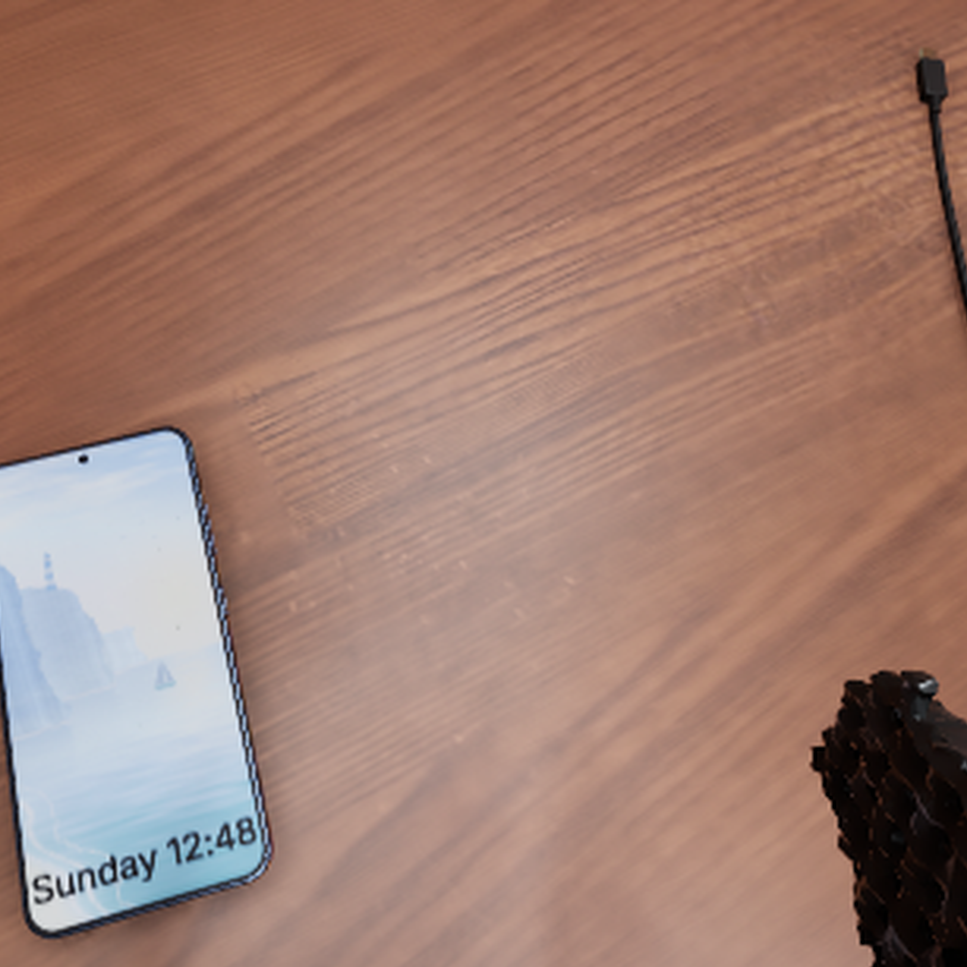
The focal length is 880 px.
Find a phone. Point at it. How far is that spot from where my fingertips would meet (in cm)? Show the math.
Where the fingertips would meet: pixel (409, 711), depth ≈ 10.1 cm
Phone: pixel (121, 647), depth ≈ 29.1 cm
Forward = object depth − fingertip depth = 29.1 − 10.1 = 19.0 cm
Right of the fingertips ≈ -10.0 cm
Down from the fingertips ≈ 2.4 cm
Straight-line distance = √(forward² + right² + down²) = √(19.0² + (-10.0)² + 2.4²) = 21.6 cm
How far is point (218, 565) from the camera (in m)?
0.311
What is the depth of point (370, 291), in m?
0.353
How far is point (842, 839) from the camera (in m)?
0.099
